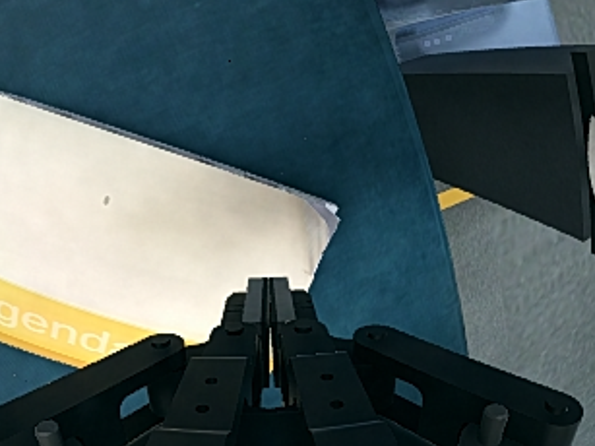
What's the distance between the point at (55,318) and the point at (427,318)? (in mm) 242 millimetres
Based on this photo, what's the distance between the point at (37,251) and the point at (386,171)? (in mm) 204 millimetres
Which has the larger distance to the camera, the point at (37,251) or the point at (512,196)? the point at (512,196)
